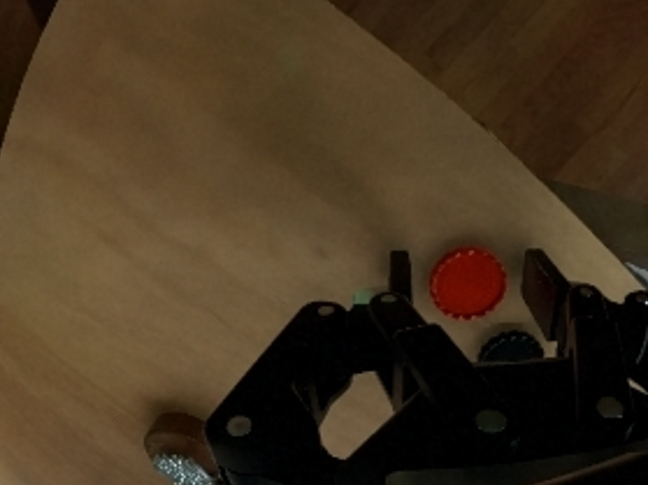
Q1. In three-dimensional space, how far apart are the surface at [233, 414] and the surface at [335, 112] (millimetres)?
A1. 112

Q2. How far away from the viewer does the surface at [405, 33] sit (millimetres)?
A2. 786

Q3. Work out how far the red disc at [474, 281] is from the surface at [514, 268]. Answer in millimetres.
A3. 19

